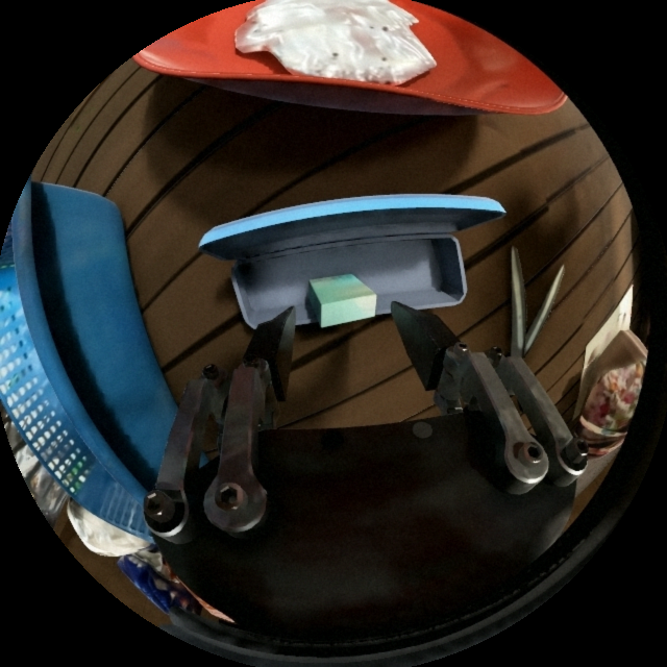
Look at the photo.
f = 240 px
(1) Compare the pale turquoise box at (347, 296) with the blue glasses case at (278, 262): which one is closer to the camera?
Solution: The pale turquoise box is the nearer one.
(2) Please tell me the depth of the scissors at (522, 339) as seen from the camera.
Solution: That's 7.5 inches.
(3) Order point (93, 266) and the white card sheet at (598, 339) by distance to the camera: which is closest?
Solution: Point (93, 266) sits closer.
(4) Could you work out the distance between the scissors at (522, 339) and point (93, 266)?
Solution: Estimated: 15.1 inches.
